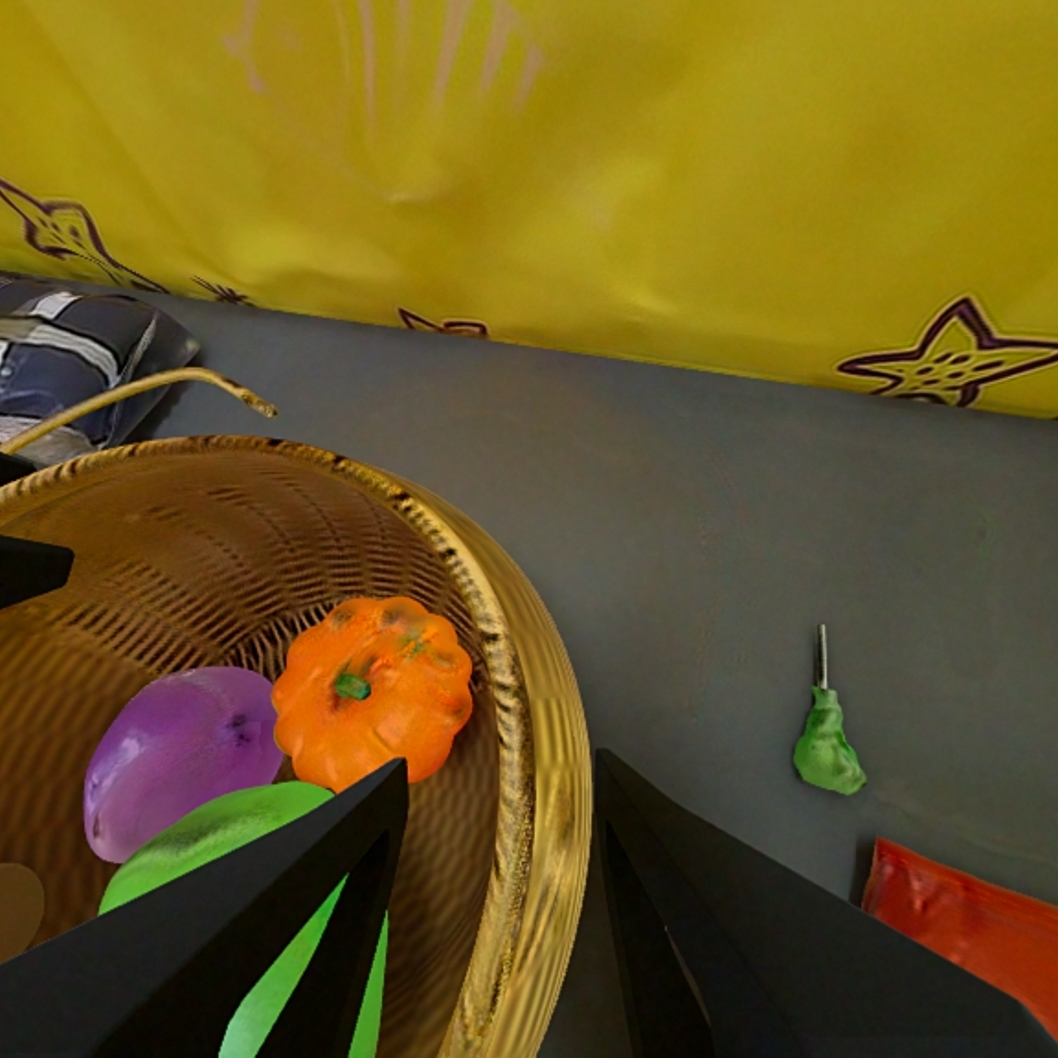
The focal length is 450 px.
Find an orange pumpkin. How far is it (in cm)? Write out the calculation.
Position in the image: (405, 687)
Edge pixels: (271, 695), (469, 695)
Span in pixels = 469 - 271 = 198 px
Real span ~ 7.9 cm
Depth = focal length * real span / span in pixels = 450 * 7.9 / 198 = 18.0 cm
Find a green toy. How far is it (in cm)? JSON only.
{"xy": [827, 746], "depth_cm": 20.1}
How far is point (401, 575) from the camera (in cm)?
24.4
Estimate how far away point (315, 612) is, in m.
0.255
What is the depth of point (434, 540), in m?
0.125
